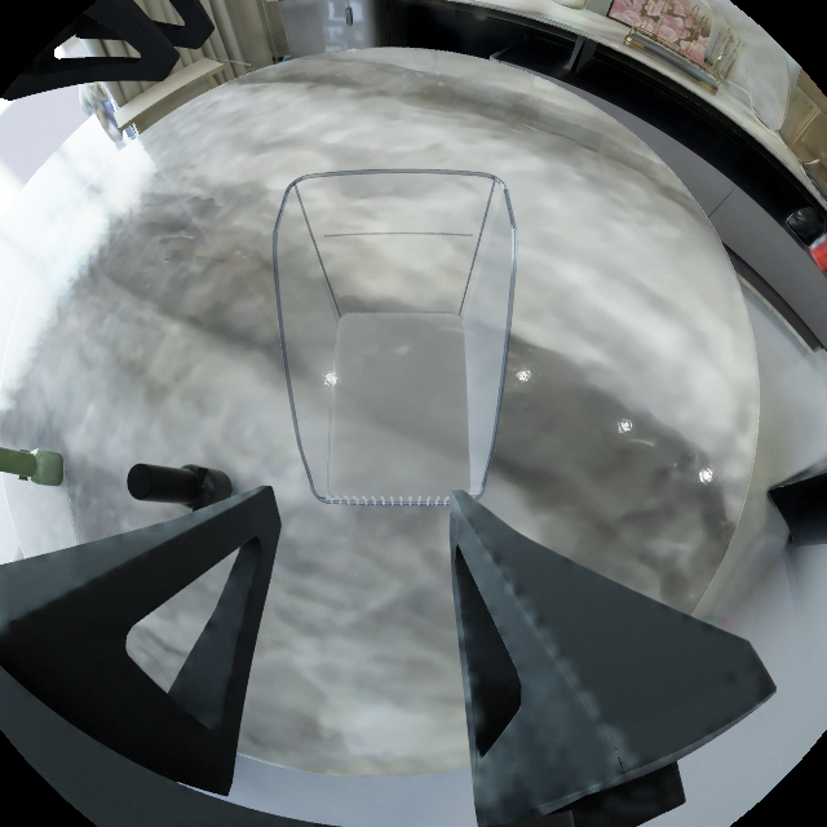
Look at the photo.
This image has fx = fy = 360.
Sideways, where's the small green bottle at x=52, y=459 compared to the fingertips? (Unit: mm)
298 mm to the left
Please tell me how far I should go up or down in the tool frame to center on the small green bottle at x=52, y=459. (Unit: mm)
54 mm down
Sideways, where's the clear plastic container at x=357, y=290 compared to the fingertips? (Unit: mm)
21 mm to the left
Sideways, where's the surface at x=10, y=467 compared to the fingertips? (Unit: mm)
299 mm to the left
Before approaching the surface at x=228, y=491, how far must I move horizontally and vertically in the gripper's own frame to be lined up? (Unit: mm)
103 mm to the left, 65 mm down
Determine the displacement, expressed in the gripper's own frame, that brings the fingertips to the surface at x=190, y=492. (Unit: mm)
110 mm to the left, 47 mm down, 63 mm forward
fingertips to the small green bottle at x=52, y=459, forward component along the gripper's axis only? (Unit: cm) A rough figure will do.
9 cm
